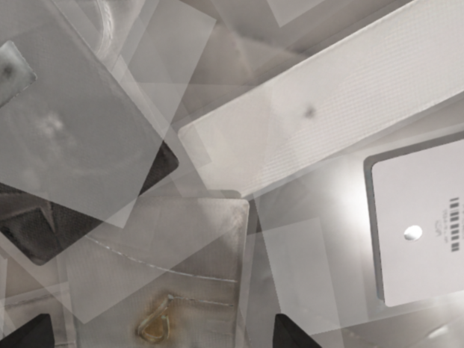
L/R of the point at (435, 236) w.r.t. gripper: right
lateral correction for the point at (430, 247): right
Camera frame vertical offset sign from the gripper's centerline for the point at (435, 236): up
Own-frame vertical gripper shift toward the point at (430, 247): up
